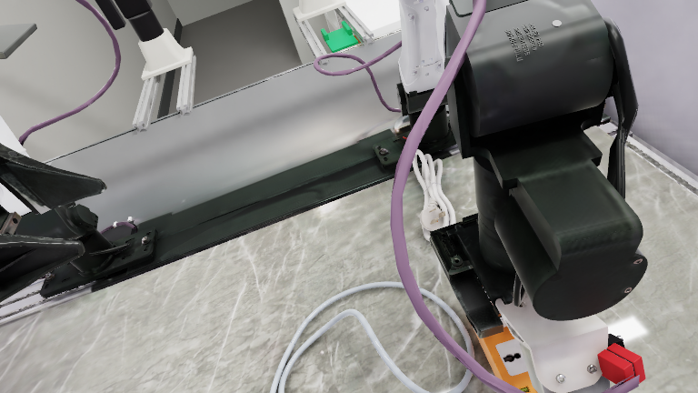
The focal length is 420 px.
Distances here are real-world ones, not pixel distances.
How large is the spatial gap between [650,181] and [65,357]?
2.830 ft

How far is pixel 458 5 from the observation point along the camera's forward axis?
221mm

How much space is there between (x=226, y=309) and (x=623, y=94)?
0.540 meters

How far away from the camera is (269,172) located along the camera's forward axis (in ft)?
2.615

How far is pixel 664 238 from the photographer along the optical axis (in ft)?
1.633

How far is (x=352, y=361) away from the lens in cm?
49.0

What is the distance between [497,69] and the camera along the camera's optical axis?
0.203m

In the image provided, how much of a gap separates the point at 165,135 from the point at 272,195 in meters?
0.452

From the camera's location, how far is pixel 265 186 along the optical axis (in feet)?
2.511

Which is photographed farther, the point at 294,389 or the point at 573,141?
the point at 294,389

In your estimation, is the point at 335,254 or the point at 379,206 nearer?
the point at 335,254

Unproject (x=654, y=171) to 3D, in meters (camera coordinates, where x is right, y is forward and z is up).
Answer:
(0.421, 0.572, 0.034)

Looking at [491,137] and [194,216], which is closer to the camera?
[491,137]

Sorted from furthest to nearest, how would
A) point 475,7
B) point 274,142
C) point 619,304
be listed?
point 274,142, point 619,304, point 475,7

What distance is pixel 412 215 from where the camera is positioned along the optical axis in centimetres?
63.1

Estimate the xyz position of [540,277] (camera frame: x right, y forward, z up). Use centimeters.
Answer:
(9.4, 20.3, -4.0)

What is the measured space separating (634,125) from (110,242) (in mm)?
907

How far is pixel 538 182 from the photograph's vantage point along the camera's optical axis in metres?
0.212

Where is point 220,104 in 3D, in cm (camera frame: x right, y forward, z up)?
(-33.3, 107.4, 23.9)

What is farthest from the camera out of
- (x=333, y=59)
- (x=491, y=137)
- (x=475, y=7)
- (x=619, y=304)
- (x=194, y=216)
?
(x=333, y=59)

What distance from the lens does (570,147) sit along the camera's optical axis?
0.731 feet

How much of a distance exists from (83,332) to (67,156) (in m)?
0.655

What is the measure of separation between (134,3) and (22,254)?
42.79 inches
